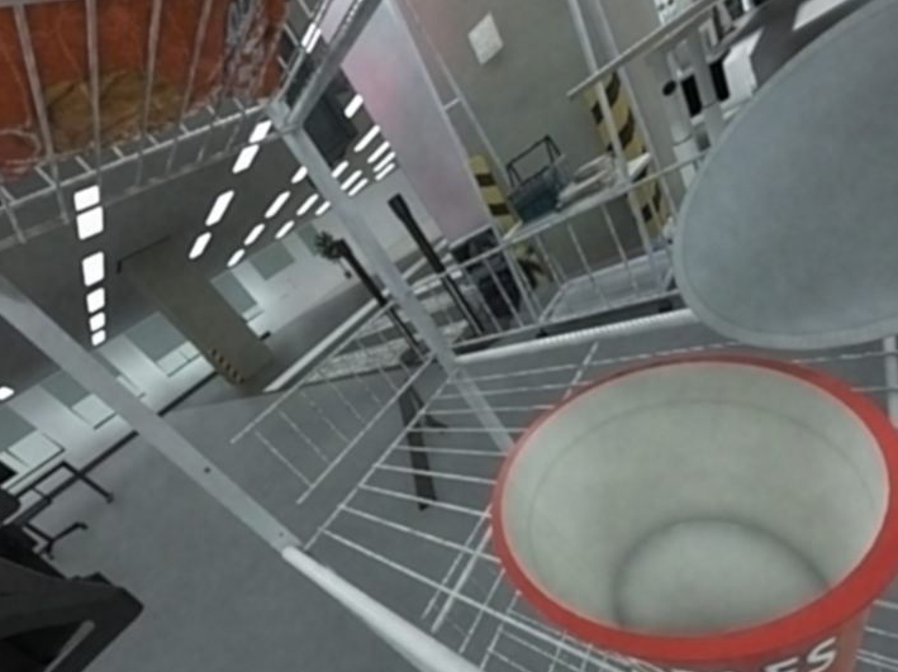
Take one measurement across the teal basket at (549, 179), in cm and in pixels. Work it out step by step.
True size ≈ 25.9 cm
Edges: (510, 200), (566, 160)
Size in pixels = √((566 - 510)² + (200 - 160)²) = 69 px
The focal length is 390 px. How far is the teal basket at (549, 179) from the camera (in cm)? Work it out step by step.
Distance from the camera = focal length · true size / size in pixels = 390 · 25.9 / 69 = 146.4 cm
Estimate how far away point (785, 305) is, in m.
0.109
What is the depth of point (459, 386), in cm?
46.2
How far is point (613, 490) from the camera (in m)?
0.154
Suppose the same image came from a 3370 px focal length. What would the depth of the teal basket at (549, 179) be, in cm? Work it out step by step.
Distance from the camera = focal length · true size / size in pixels = 3370 · 25.9 / 69 = 1265.0 cm
